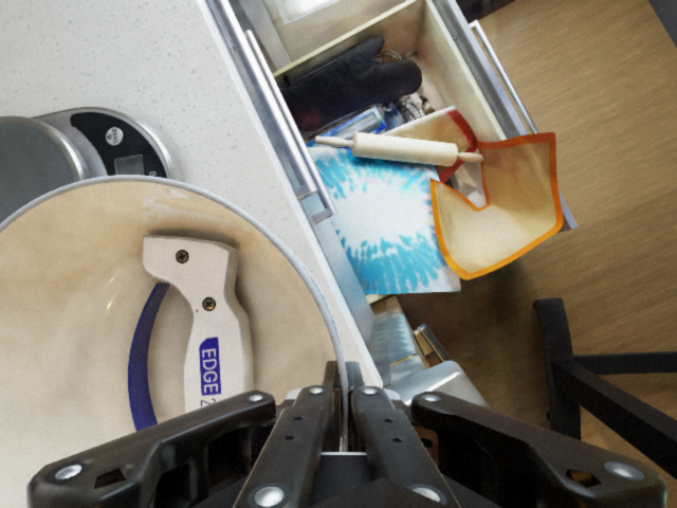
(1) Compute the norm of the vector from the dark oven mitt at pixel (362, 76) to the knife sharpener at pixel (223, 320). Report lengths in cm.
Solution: 86.6 cm
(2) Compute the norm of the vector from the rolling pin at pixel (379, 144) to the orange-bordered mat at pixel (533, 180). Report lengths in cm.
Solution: 35.4 cm
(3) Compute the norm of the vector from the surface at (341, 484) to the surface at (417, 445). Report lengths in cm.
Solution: 1.7 cm
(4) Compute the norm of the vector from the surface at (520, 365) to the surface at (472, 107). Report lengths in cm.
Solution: 78.1 cm
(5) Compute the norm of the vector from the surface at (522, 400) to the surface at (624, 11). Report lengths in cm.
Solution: 125.0 cm
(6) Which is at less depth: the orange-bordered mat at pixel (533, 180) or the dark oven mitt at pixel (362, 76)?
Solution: The orange-bordered mat
